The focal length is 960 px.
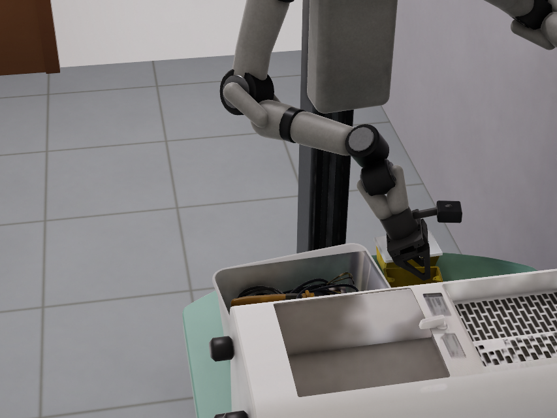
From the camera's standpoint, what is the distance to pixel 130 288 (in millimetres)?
3004

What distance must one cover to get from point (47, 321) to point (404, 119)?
1561 mm

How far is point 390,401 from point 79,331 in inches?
69.71

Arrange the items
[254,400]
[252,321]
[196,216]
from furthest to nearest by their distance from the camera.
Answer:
[196,216] > [252,321] > [254,400]

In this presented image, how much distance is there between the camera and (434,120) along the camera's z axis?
3301mm

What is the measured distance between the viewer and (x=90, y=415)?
2.579m

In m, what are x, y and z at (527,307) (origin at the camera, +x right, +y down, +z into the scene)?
(0.372, 0.148, 1.422)

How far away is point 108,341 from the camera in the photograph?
2809mm

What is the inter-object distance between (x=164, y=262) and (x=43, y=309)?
1.364 ft

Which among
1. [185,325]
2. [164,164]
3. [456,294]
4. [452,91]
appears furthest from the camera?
[164,164]

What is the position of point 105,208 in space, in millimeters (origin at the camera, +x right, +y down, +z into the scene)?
(-602, -1, 3350)

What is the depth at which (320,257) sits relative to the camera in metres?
1.655

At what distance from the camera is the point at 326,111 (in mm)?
2035

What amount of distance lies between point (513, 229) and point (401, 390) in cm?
155.8

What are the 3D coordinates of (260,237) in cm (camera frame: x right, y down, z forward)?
(-5.9, 9.5, 322.2)

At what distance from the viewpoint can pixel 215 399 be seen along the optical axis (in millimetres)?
1596

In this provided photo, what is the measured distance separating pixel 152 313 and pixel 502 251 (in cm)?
106.2

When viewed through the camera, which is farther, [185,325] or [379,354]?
[185,325]

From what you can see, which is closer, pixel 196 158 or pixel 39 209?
pixel 39 209

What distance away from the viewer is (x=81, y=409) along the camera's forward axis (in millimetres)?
2594

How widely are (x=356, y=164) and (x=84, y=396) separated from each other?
1434 mm

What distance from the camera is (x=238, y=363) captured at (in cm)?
134.5

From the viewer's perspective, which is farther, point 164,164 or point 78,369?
point 164,164
